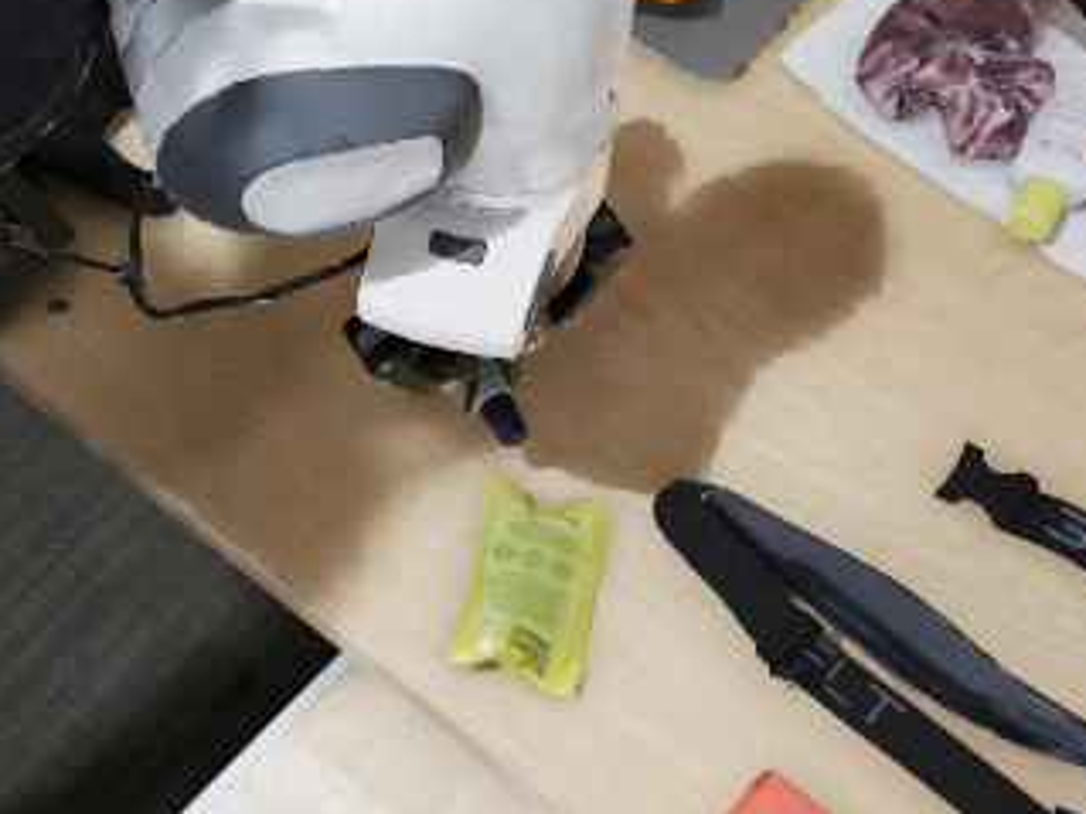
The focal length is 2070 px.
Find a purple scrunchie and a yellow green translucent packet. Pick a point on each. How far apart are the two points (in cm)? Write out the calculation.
Purple scrunchie: at (988, 124), depth ≈ 104.8 cm
Yellow green translucent packet: at (553, 567), depth ≈ 96.5 cm
Gap across the image ≈ 32.1 cm
Depth gap = 104.8 − 96.5 = 8.3 cm
Distance = √(gap across the image² + depth gap²) = √(32.1² + 8.3²) = 33.2 cm
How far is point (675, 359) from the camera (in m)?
1.025
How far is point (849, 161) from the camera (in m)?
1.064
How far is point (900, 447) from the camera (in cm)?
99.8
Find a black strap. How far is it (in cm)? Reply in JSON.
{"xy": [760, 550], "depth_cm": 94.8}
